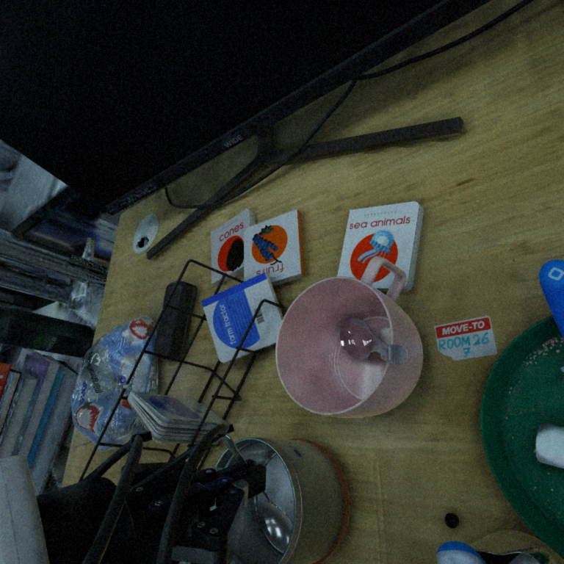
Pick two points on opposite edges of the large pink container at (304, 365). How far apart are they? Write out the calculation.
Physical size ≈ 13.6 cm
Edge pixels: (275, 359), (415, 326)
Apparent size = √((415 - 275)² + (359 - 326)²) = 144 px
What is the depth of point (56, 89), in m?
0.590
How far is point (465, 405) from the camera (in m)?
0.362
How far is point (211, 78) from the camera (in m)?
0.526
